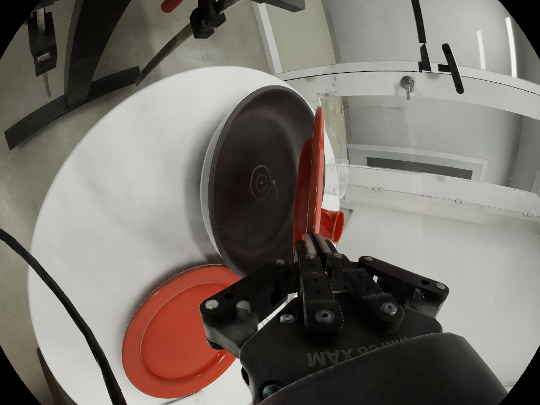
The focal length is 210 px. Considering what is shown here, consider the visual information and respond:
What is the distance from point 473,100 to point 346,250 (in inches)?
52.42

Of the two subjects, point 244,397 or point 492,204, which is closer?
point 244,397

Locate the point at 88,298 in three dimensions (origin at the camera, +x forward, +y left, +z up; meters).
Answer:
(0.146, 0.191, -0.101)

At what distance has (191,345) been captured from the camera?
0.261 meters

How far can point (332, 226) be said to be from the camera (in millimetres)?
497

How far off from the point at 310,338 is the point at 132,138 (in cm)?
22.3

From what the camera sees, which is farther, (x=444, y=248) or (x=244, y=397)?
(x=444, y=248)

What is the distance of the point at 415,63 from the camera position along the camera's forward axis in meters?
0.860

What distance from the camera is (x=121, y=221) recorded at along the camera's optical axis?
0.180m

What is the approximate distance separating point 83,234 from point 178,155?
0.140m

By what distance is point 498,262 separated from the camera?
0.768 metres

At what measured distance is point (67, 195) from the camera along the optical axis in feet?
0.423

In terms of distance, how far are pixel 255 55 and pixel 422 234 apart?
5.844ft

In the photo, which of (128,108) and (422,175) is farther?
(422,175)

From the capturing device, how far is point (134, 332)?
17.1 cm

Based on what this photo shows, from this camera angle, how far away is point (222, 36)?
3.315 ft

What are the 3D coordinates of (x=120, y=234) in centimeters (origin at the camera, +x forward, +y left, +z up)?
(18.0, 15.6, -3.4)
